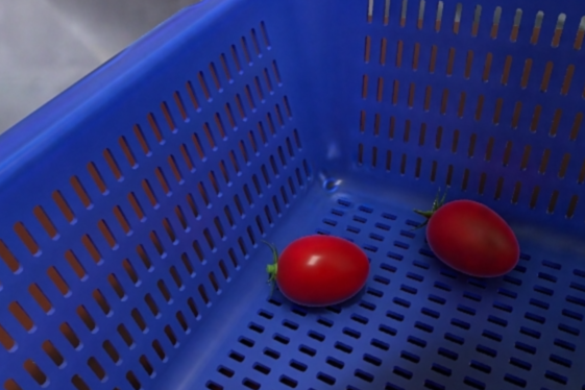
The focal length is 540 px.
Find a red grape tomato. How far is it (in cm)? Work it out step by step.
Position in the image: (324, 261)
Endpoints: (268, 275), (369, 265)
Size in pixels = sqrt((369 - 268)^2 + (275 - 265)^2) = 101 px
Physical size ≈ 4.0 cm
Depth = focal length * physical size / size in pixels = 540 * 4.0 / 101 = 21.4 cm
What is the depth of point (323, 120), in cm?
26.5
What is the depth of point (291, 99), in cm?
24.7
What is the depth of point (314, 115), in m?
0.26
